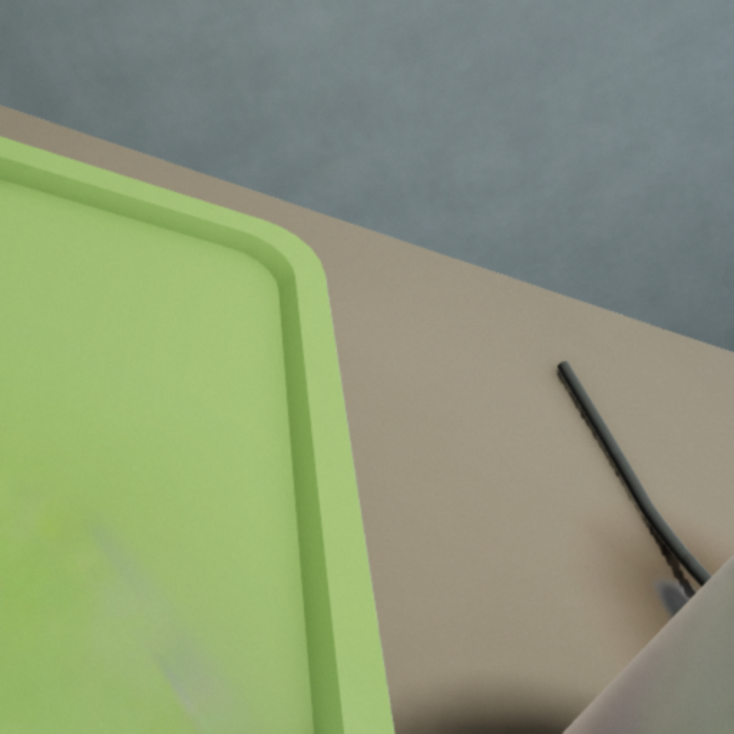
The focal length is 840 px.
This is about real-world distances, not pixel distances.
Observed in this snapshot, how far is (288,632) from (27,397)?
81 millimetres

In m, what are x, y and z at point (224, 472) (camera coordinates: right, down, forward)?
(-0.035, 0.026, 0.205)

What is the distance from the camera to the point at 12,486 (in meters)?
0.176

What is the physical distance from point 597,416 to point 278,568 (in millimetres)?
360

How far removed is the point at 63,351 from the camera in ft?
0.689

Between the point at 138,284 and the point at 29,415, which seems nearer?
the point at 29,415

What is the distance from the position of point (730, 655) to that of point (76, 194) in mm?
214

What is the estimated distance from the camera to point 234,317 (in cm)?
25.1

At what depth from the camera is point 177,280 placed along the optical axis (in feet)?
0.824

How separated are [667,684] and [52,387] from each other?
0.155 metres

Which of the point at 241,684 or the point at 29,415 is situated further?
the point at 29,415

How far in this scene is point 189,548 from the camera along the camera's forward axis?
18.4 centimetres

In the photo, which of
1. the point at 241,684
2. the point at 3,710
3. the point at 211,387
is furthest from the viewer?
the point at 211,387

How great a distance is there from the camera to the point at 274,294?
10.56 inches

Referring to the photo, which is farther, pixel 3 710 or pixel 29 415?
pixel 29 415

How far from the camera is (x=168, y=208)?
0.268 m

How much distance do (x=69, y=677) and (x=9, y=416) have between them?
63mm

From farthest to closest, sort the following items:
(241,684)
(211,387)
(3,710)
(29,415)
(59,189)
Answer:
(59,189), (211,387), (29,415), (241,684), (3,710)

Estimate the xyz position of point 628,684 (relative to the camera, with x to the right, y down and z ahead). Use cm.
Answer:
(6.5, 7.9, 20.9)

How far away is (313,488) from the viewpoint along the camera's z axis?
0.208 m

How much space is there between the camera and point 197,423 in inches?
8.36

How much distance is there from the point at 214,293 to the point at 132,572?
4.08 inches

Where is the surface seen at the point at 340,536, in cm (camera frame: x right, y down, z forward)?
(-0.6, 4.0, 19.9)
